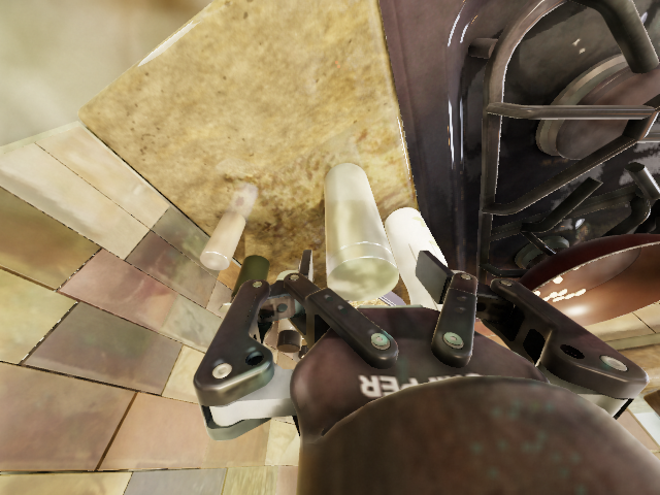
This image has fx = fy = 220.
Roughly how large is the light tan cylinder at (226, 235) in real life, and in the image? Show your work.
True span ≈ 8.3 cm
Edge pixels: (210, 269), (238, 213)
Span in the image = √((238 − 210)² + (269 − 213)²) = 63 px
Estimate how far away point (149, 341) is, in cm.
20.9
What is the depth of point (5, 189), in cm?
16.0
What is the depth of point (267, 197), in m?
0.283
